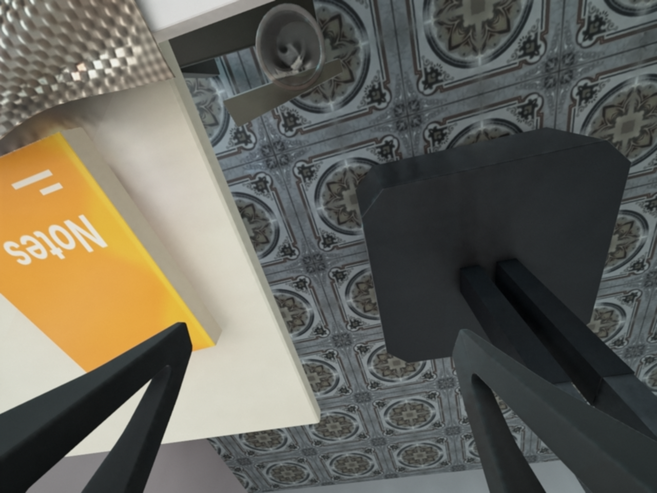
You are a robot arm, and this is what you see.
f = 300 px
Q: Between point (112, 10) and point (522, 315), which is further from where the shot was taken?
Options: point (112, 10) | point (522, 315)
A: point (522, 315)
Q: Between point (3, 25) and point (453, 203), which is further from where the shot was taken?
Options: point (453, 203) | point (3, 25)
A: point (453, 203)
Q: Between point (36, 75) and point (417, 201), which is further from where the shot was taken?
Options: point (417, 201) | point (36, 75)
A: point (417, 201)
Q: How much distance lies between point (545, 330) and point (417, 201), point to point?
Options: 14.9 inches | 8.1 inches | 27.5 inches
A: 14.9 inches
